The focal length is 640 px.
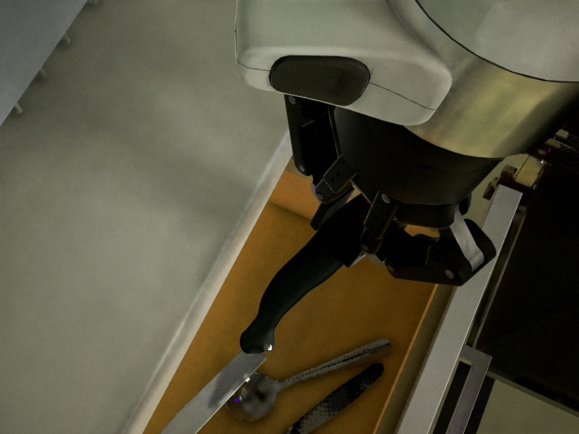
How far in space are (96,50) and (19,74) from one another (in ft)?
0.27

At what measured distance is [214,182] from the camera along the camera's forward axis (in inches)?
18.26

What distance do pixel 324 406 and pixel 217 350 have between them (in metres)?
0.11

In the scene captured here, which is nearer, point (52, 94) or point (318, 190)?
point (318, 190)

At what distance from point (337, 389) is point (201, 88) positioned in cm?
28.1

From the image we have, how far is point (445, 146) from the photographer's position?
0.22 metres

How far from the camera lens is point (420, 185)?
0.850 ft

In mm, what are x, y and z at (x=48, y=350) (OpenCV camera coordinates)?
(-159, 88, 424)

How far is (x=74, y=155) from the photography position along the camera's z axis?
47.9cm

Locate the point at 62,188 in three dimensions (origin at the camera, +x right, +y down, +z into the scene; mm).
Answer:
(-166, -21, 469)

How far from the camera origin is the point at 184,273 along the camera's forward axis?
0.44 m

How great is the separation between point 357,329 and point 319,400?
7.2 centimetres

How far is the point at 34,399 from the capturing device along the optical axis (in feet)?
1.35

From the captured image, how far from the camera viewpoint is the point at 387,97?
0.21 metres

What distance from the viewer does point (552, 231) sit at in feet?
1.81

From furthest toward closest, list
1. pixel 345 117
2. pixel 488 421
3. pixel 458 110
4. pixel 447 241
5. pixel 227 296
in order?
1. pixel 488 421
2. pixel 227 296
3. pixel 447 241
4. pixel 345 117
5. pixel 458 110
